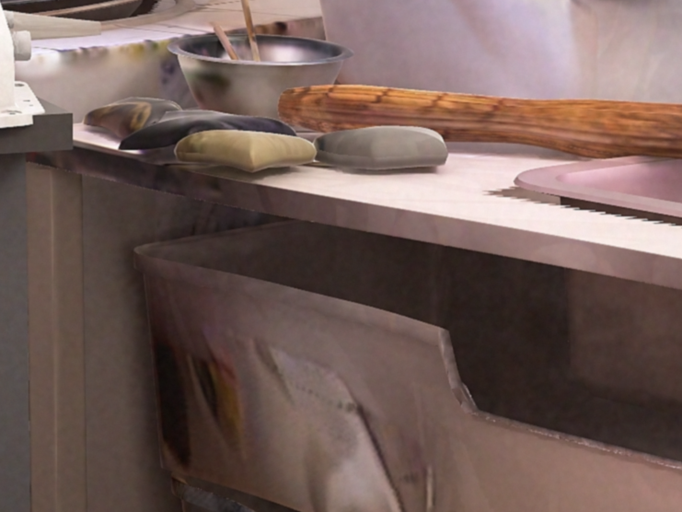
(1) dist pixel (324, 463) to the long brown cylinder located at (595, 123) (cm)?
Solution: About 37 cm apart.
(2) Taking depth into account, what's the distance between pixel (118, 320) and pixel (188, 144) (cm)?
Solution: roughly 36 cm
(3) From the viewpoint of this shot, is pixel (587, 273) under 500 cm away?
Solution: Yes.
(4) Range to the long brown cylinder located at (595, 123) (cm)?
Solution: Around 297 cm.
